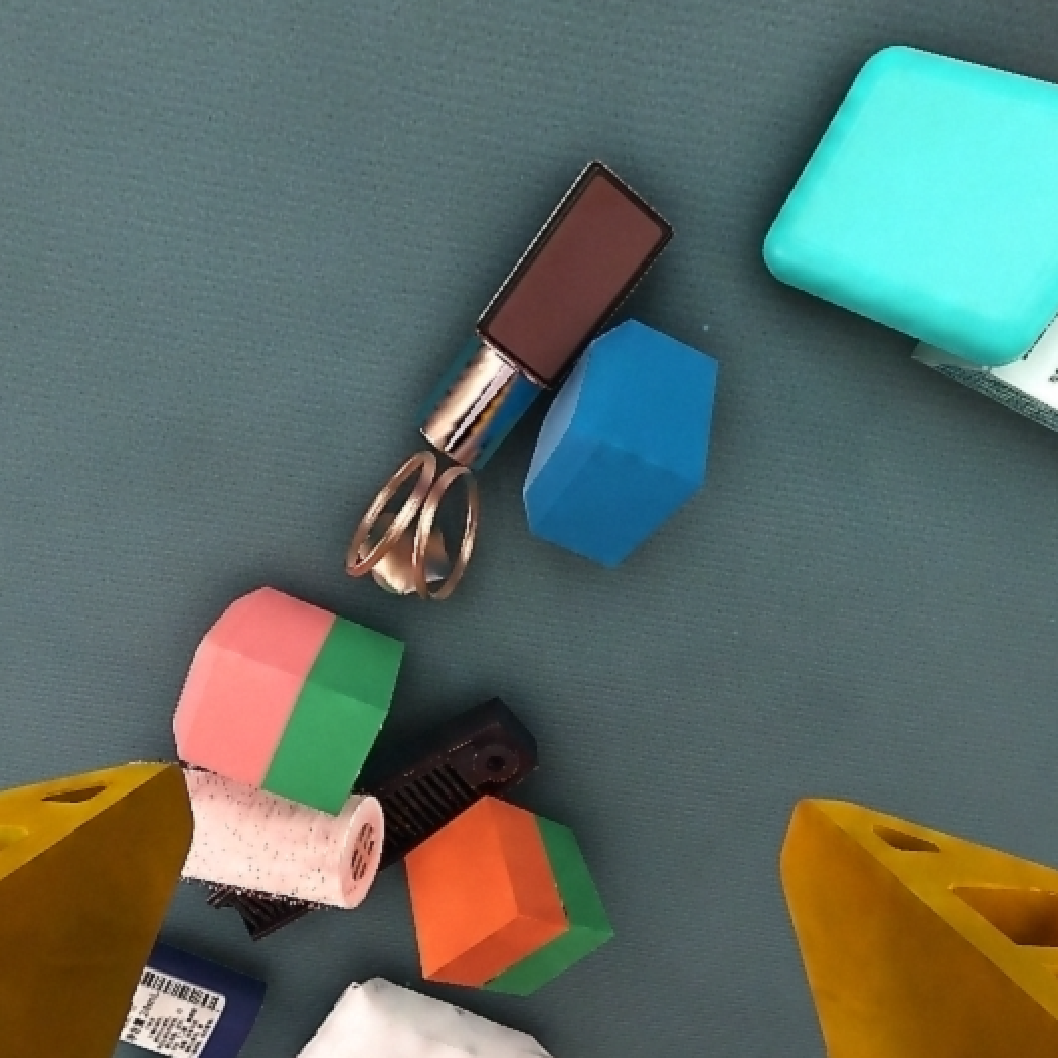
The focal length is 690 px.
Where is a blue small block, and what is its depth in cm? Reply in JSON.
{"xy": [638, 475], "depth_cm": 11.9}
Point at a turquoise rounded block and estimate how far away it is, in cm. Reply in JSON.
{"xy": [952, 218], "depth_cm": 11.6}
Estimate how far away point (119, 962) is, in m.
0.082
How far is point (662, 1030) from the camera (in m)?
0.239
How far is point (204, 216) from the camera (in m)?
0.142
